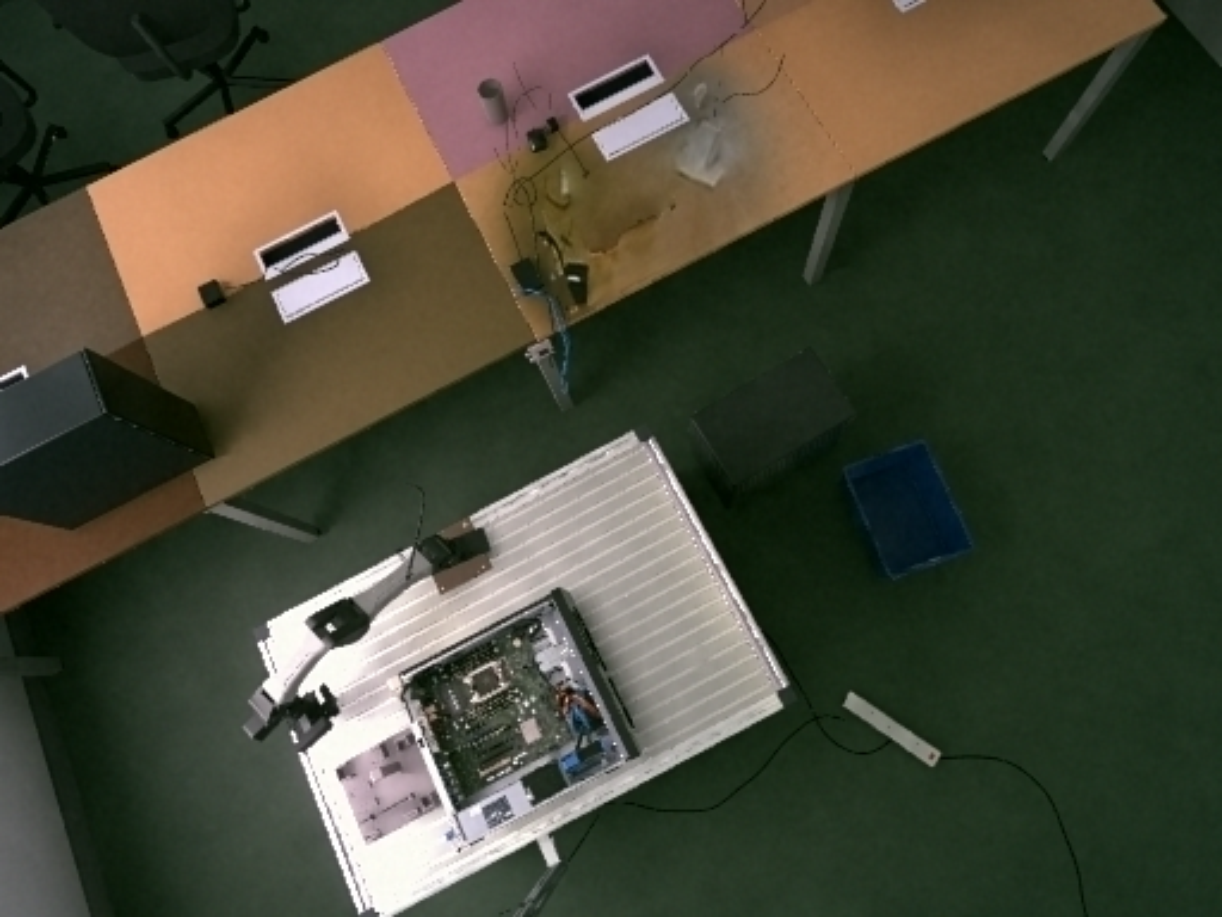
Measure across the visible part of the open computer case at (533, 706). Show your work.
True size ≈ 47.1 cm
Endpoints: (425, 764), (605, 668)
Size in pixels = √((605 − 425)² + (764 − 668)²) = 204 px
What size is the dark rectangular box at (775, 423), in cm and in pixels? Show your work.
True size ≈ 53.5 cm
Endpoints: (701, 468), (837, 387)
Size in pixels = √((837 − 701)² + (468 − 387)²) = 158 px
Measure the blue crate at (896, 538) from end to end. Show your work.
True size ≈ 40.4 cm
Endpoints: (879, 453), (928, 566)
Size in pixels = √((928 − 879)² + (566 − 453)²) = 123 px
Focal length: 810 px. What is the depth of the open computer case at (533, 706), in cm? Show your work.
Distance = focal length × true size / size in pixels = 810 × 47.1 / 204 = 187.0 cm
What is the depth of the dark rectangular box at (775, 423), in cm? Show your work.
Distance = focal length × true size / size in pixels = 810 × 53.5 / 158 = 274.3 cm
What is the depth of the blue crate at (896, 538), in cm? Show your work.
Distance = focal length × true size / size in pixels = 810 × 40.4 / 123 = 266.0 cm
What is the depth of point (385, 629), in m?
2.142
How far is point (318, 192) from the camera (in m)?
2.563
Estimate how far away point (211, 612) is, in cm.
303.5
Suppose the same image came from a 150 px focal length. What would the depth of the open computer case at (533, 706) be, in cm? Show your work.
Distance = focal length × true size / size in pixels = 150 × 47.1 / 204 = 34.6 cm
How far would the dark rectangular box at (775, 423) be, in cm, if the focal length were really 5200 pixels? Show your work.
Distance = focal length × true size / size in pixels = 5200 × 53.5 / 158 = 1760.8 cm
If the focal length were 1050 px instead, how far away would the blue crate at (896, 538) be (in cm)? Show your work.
Distance = focal length × true size / size in pixels = 1050 × 40.4 / 123 = 344.9 cm
